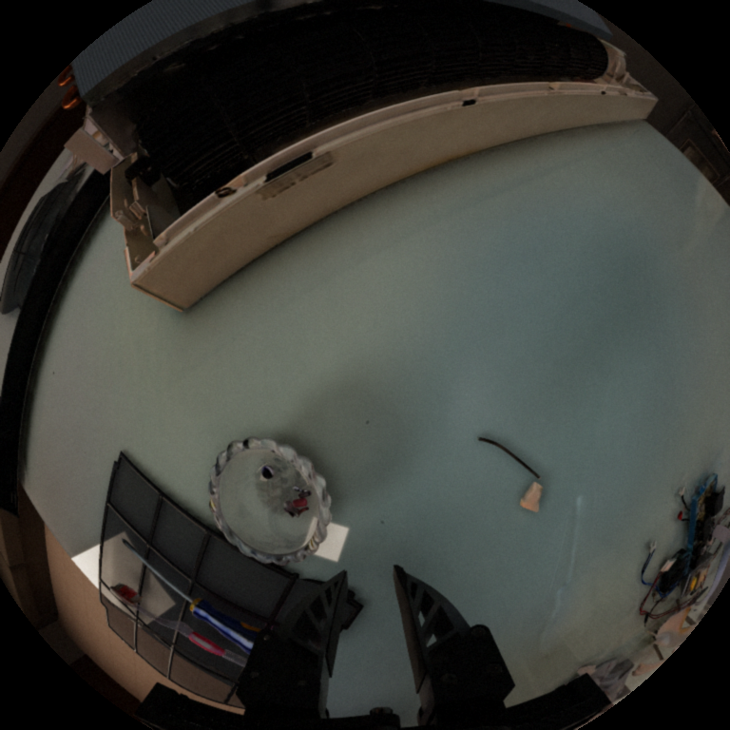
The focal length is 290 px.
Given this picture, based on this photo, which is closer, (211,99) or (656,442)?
(211,99)

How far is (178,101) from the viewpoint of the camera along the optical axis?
131mm

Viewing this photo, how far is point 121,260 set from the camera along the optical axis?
241mm

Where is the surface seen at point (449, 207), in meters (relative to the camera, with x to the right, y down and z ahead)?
(0.074, -0.139, 0.224)

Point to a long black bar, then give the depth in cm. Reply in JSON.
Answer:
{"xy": [42, 297], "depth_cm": 22.3}

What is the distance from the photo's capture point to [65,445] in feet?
0.707

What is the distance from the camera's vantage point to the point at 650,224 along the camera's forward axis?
0.215 metres

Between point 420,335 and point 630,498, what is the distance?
269mm

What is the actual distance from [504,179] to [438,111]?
0.109m

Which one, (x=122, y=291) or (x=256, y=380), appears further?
(x=122, y=291)

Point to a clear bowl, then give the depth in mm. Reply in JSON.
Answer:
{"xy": [242, 503], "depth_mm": 189}

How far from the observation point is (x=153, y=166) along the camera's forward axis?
6.95 inches

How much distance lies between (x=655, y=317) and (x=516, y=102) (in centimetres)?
26.2

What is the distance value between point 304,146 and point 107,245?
306mm

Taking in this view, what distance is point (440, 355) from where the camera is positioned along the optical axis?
20.7cm

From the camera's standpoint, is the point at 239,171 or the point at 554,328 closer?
the point at 554,328

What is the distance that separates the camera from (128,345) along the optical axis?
224 mm

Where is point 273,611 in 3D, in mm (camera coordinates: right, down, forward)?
(-80, 214, 180)

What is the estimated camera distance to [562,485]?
0.187 metres
